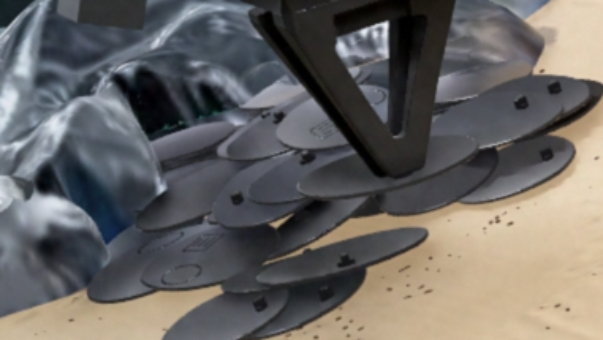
Compare the depth of the dark grey oval disc at (440, 157) and the point at (284, 68). Which is farther?
point at (284, 68)

What's the distance from my viewpoint to the point at (178, 7), in meters? Round it. Number only.
1.30

What depth does the camera see the point at (211, 250) at, in meters? Round it. Number only.
1.14

Which object has the greater depth, the point at (507, 244) or the point at (197, 78)?
point at (197, 78)

What's the depth of the point at (573, 176) in this frame, in meters? Round it. Number only.
1.08

